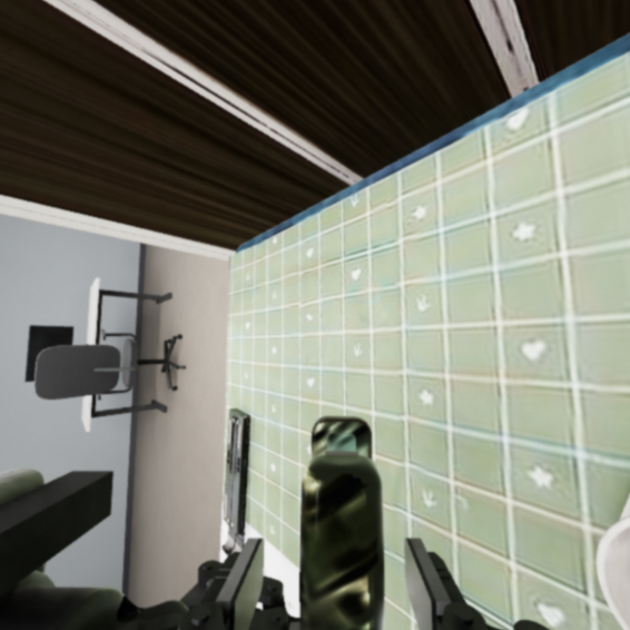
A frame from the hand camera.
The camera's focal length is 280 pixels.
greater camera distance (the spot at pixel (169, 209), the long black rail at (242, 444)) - The spot at pixel (169, 209)
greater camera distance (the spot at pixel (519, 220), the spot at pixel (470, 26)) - The spot at pixel (470, 26)
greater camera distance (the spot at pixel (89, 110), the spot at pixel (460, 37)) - The spot at pixel (89, 110)
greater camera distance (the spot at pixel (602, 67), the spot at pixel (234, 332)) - The spot at pixel (234, 332)
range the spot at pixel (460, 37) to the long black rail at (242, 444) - 85.8 centimetres
